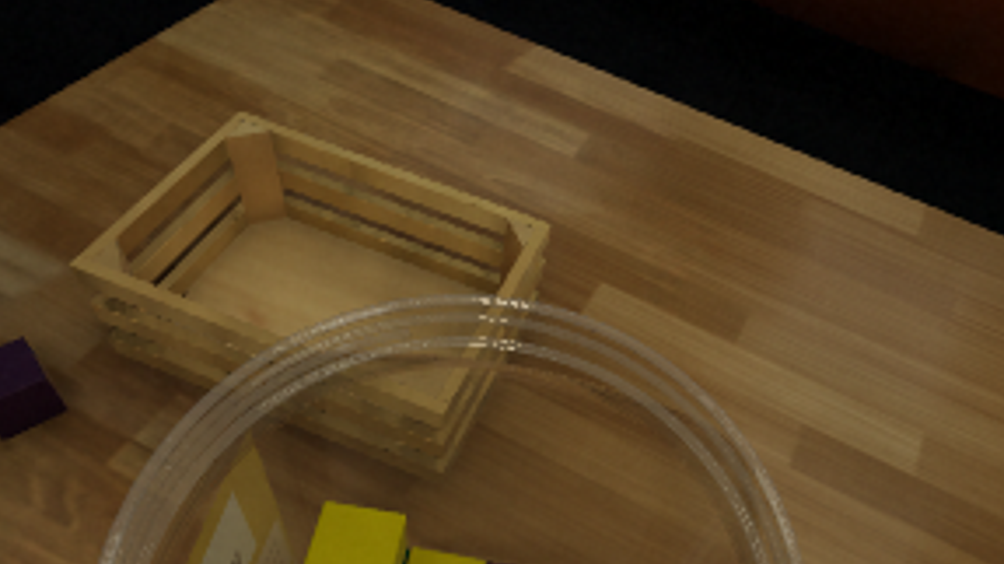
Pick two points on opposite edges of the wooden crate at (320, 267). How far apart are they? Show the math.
Actual size ≈ 15.0 cm
Edge pixels: (89, 287), (452, 189)
Size in the image = sqrt((452 - 89)^2 + (287 - 189)^2) = 376 px
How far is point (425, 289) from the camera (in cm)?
38.6
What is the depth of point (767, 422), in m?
0.369
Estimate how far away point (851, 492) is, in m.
0.352
